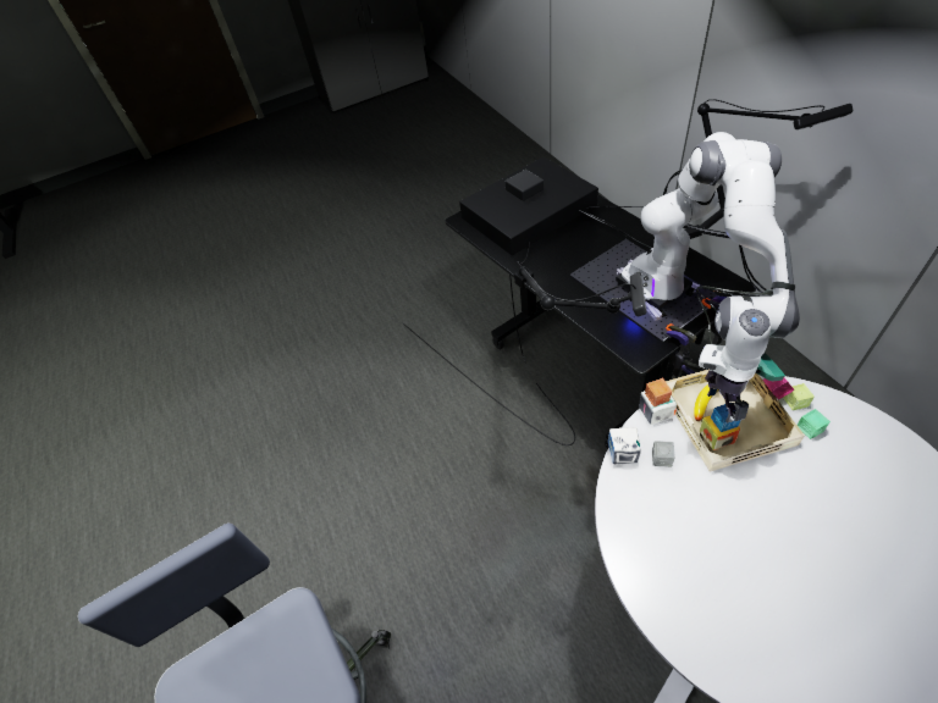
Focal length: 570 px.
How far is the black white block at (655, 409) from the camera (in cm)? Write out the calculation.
Physical span ≈ 10.7 cm
Endpoints: (639, 407), (675, 412)
Span in pixels = √((675 - 639)² + (412 - 407)²) = 36 px
Distance from the camera = focal length · physical span / span in pixels = 570 · 10.7 / 36 = 169.4 cm
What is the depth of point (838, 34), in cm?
195.4
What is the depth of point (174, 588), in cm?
146.8
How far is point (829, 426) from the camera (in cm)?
168.8
